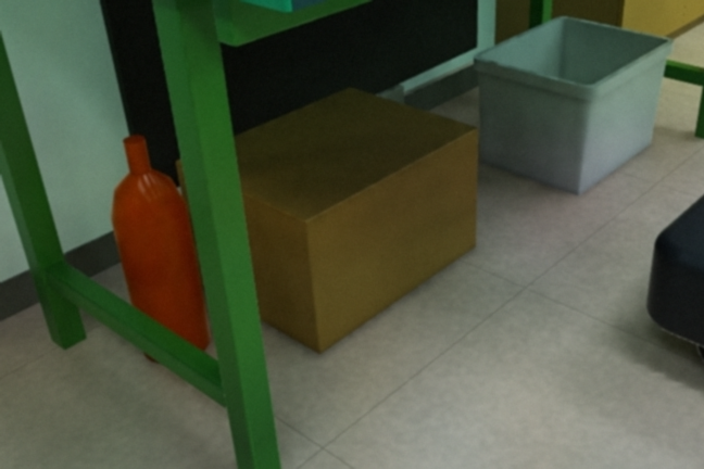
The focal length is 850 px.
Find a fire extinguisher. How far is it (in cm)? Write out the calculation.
Position in the image: (149, 200)
Opposite edges: (118, 252), (192, 238)
Size in pixels = sqrt((192 - 118)^2 + (252 - 238)^2) = 75 px
Actual size ≈ 12.9 cm
Depth = focal length * actual size / size in pixels = 850 * 12.9 / 75 = 146.2 cm
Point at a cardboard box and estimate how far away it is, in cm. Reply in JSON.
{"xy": [359, 157], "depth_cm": 169.1}
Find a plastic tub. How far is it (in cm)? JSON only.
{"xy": [598, 79], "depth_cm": 244.2}
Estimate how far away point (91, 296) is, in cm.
149.3
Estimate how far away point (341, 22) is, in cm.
214.3
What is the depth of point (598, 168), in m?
2.19
